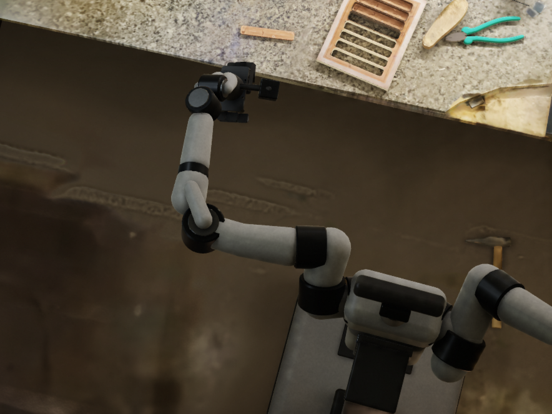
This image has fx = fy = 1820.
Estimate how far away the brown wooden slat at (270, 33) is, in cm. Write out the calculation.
Actual size ≈ 12.4 cm
Opposite edges: (241, 29), (293, 36)
Apparent size = sqrt((293 - 241)^2 + (36 - 29)^2) = 52 px
Distance = focal length * actual size / apparent size = 1820 * 12.4 / 52 = 434.0 cm
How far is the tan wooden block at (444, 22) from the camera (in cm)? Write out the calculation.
Actual size ≈ 14.8 cm
Opposite edges: (422, 45), (466, 1)
Apparent size = sqrt((466 - 422)^2 + (45 - 1)^2) = 62 px
Distance = focal length * actual size / apparent size = 1820 * 14.8 / 62 = 434.5 cm
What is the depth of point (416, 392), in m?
4.775
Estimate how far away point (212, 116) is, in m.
3.847
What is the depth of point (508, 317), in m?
3.625
